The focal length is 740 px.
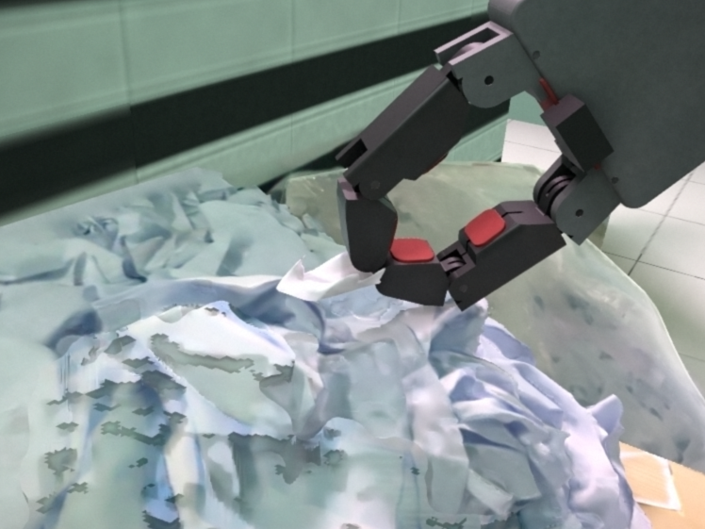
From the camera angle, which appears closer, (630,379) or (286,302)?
(286,302)

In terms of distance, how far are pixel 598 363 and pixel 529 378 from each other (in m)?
0.415

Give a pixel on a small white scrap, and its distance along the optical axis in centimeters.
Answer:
(322, 286), 47.8 centimeters

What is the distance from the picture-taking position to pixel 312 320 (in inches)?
21.22

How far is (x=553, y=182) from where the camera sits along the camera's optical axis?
0.522 m

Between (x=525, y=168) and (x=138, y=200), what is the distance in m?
0.669

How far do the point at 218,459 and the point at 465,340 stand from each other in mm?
221

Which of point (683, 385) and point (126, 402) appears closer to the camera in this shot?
point (126, 402)

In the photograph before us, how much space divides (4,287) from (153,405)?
0.605 feet

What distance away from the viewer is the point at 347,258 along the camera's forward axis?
0.523 m

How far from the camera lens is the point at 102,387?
0.393m

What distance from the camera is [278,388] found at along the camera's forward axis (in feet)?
1.397

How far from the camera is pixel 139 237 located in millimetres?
591

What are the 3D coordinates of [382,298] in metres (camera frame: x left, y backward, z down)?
(-0.024, -0.589, 0.027)

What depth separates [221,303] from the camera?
0.470m

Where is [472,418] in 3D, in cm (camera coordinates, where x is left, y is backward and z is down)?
(-7.8, -47.6, 9.9)

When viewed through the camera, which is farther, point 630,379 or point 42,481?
point 630,379

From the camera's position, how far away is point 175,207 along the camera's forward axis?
0.683 m
